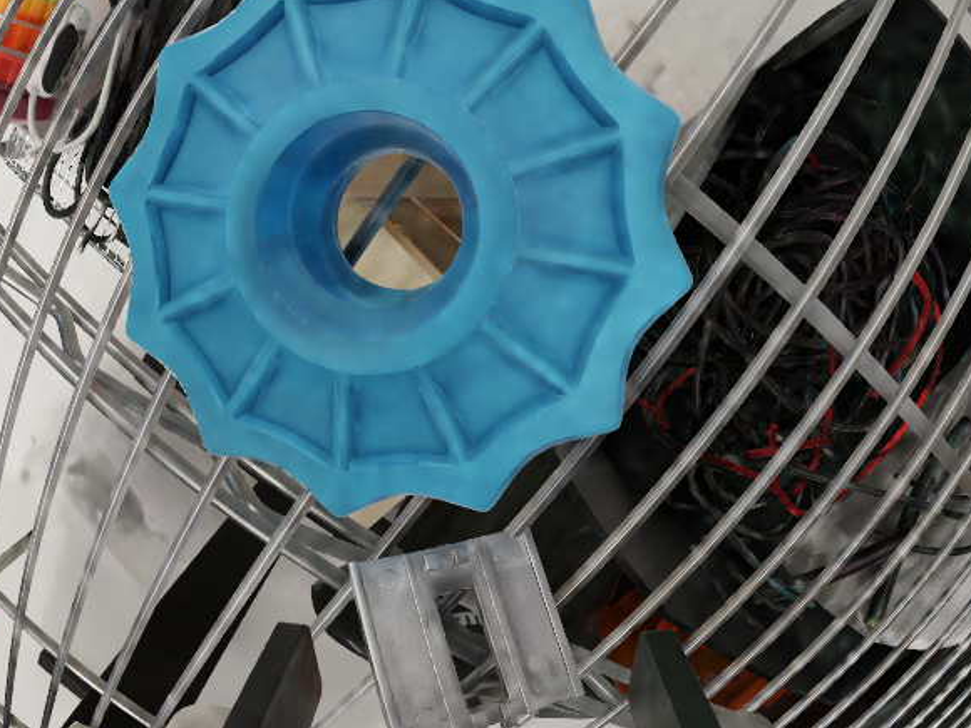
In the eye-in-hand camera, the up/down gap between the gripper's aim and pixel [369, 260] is 3.0 inches up.
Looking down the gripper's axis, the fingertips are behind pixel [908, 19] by 4.7 inches.
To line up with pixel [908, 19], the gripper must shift right.
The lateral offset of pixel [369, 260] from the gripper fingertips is 2.5 inches left.
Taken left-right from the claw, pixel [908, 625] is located 9.0 inches right.
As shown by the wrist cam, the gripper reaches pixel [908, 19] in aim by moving up.
